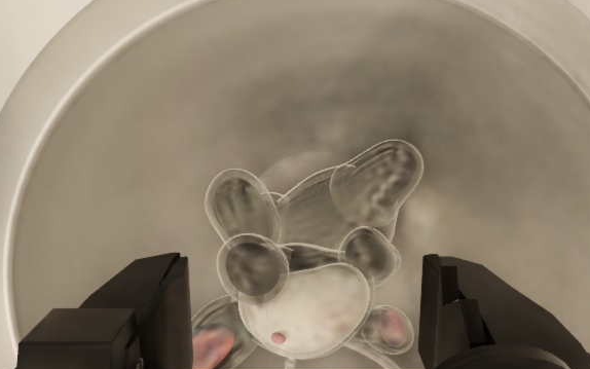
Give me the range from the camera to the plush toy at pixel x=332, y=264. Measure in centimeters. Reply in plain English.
Roughly 14.5 cm.
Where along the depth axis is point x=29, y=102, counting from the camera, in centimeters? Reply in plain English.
It's about 12.5 cm away.
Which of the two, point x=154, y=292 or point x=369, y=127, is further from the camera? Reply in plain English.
Point x=369, y=127 is farther.
